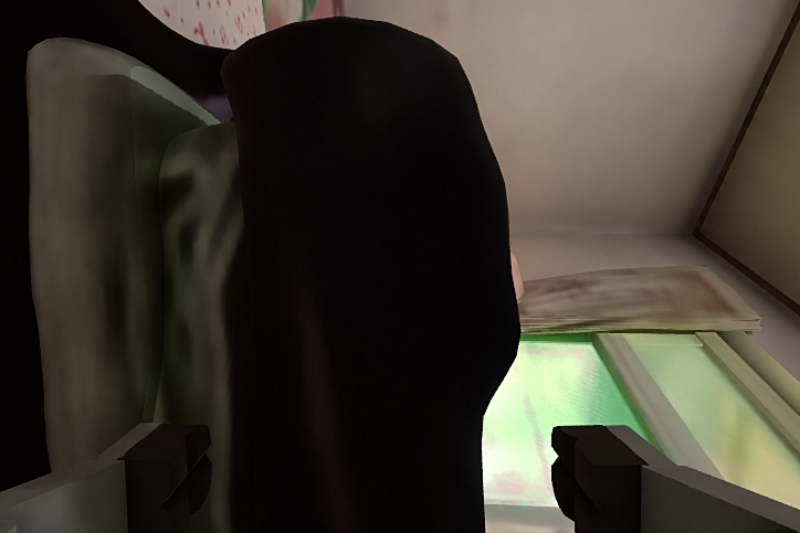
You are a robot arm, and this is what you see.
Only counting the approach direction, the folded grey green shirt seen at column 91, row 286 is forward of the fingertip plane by 1.8 centimetres.
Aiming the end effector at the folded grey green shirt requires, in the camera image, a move up.
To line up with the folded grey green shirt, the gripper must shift left.
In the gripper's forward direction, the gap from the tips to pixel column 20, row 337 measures 2.1 centimetres.
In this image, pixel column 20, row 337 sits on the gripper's left.
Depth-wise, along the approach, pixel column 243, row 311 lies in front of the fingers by 4.0 centimetres.
